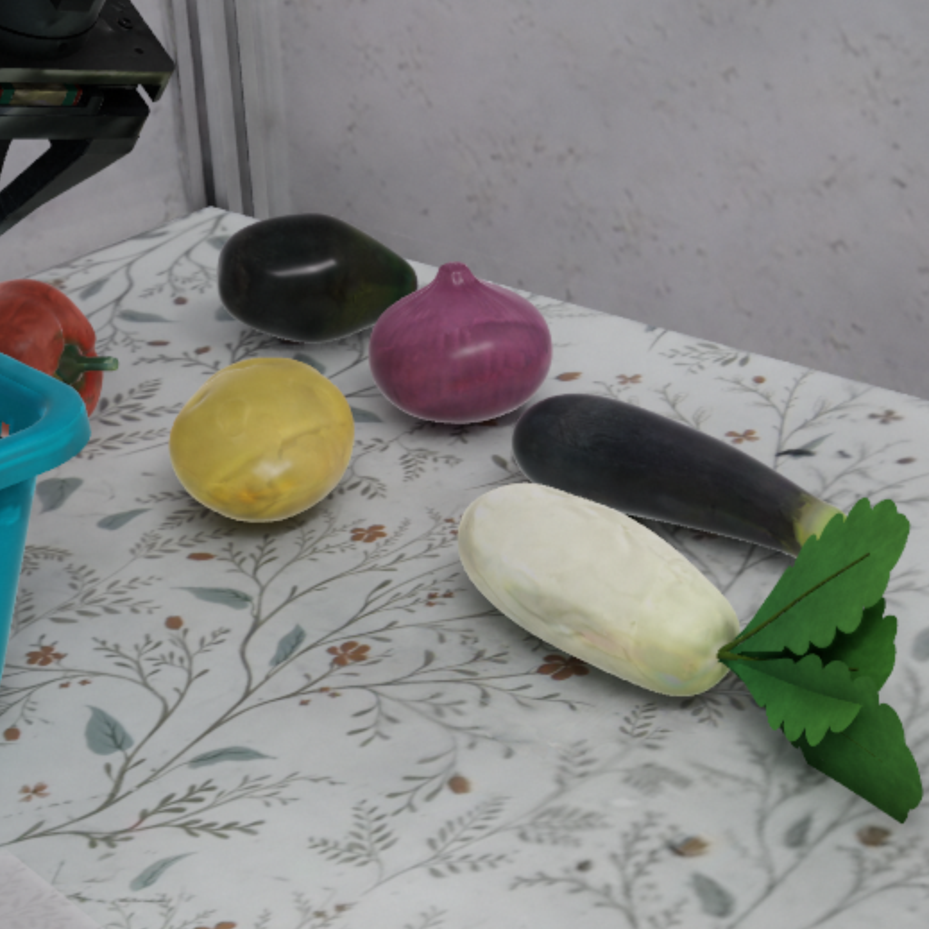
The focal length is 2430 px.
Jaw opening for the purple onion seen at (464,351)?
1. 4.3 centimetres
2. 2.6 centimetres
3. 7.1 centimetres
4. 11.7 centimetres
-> 3
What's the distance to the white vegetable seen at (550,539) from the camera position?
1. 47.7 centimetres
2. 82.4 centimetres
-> 2
